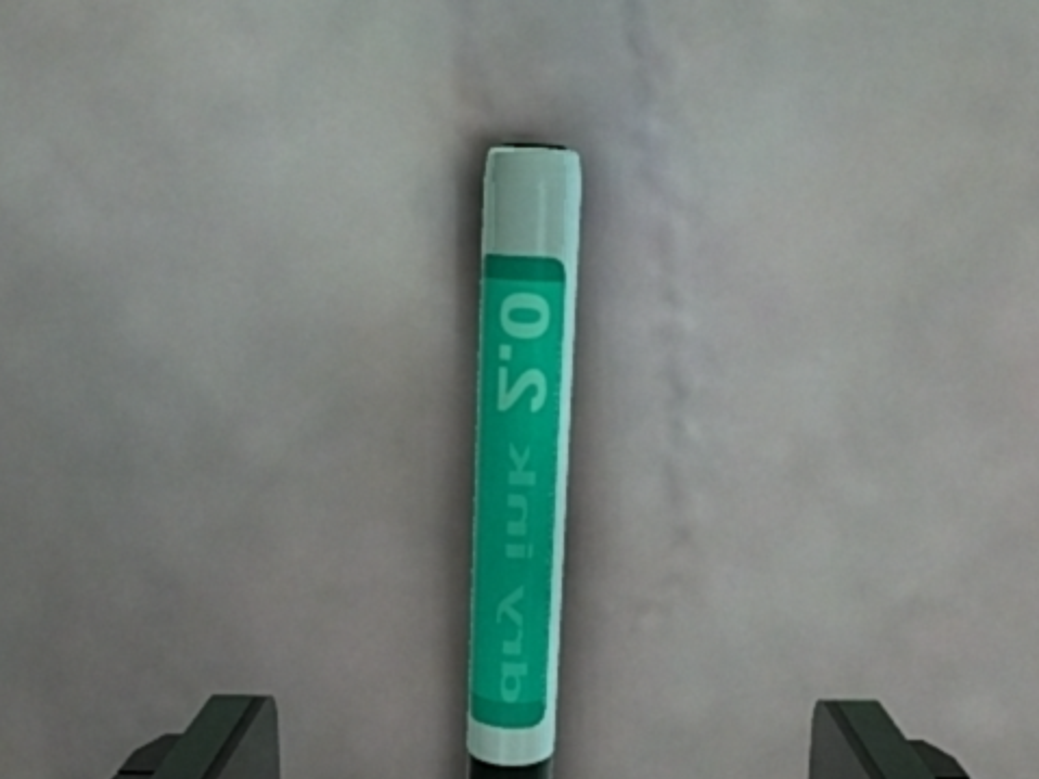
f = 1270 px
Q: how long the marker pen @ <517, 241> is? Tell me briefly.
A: Maybe 109 millimetres.
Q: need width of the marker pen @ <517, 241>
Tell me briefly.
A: I'd estimate 16 millimetres.
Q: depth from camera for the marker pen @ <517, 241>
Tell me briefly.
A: It's 210 millimetres away.
